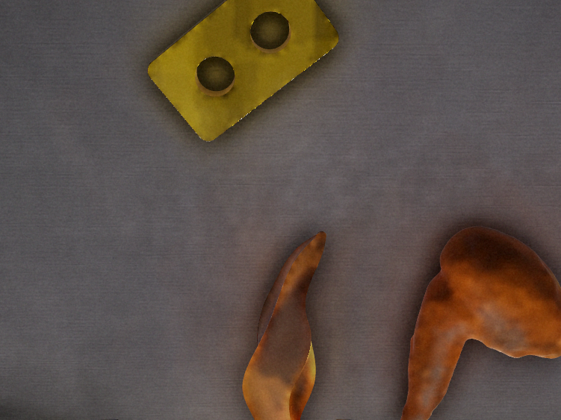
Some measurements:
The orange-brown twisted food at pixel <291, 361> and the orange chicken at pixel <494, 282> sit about 6.6 cm from each other.
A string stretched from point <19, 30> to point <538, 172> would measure 16.4 cm.
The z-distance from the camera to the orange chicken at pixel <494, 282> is 21.0 cm.
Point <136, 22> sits 19.7 cm from the camera.
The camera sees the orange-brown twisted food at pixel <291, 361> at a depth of 21.8 cm.
